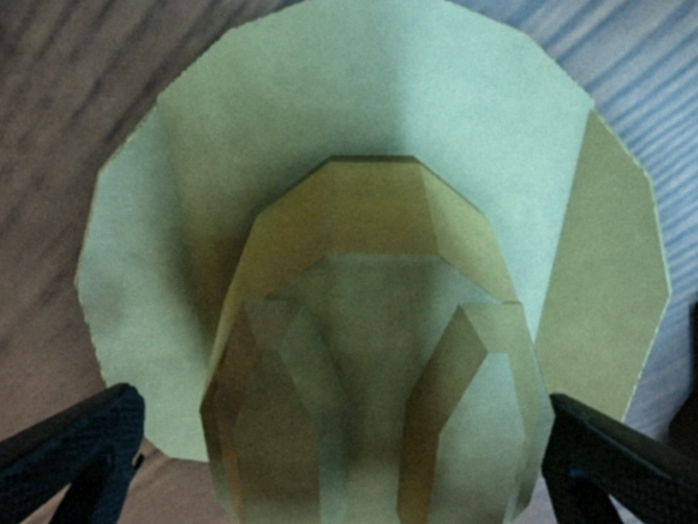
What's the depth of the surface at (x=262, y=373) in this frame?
Roughly 2.5 inches
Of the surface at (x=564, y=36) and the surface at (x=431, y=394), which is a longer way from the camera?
The surface at (x=564, y=36)
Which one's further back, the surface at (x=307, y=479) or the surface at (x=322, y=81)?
The surface at (x=322, y=81)
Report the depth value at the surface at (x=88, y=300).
Roughly 4.1 inches
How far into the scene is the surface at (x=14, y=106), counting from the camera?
Roughly 4.1 inches
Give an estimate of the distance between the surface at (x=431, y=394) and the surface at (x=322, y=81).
Roughly 2.9 inches
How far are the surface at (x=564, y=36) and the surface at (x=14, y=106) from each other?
Roughly 5.2 inches
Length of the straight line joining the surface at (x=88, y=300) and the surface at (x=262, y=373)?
Roughly 2.6 inches
